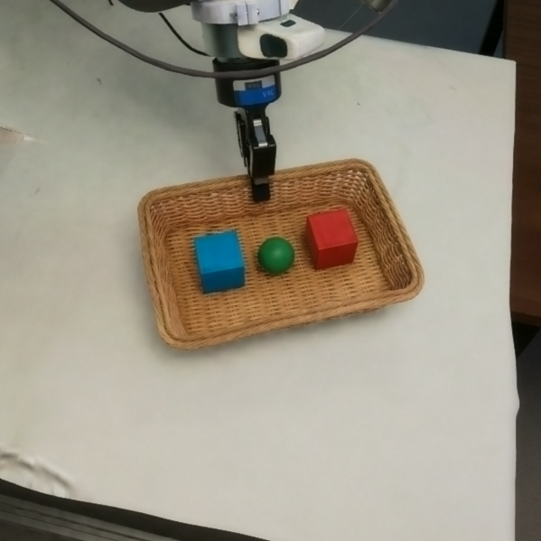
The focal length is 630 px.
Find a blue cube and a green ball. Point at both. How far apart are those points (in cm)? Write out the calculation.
Blue cube: pixel (225, 259), depth ~ 70.1 cm
Green ball: pixel (269, 254), depth ~ 71.8 cm
Gap across the image ~ 4.9 cm
Depth gap = 71.8 - 70.1 = 1.7 cm
Straight-line distance = sqrt(gap across the image**2 + depth gap**2) = sqrt(4.9**2 + 1.7**2) = 5.2 cm
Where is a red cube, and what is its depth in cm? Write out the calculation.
Pixel: (331, 242)
Edges: (325, 212), (336, 266)
Size in pixels = sqrt((336 - 325)**2 + (266 - 212)**2) = 55 px
Real size ~ 6.8 cm
Distance = focal length * real size / size in pixels = 630 * 6.8 / 55 = 77.9 cm
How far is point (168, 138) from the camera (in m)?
0.913
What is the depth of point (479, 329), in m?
0.749
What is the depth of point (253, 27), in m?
0.631
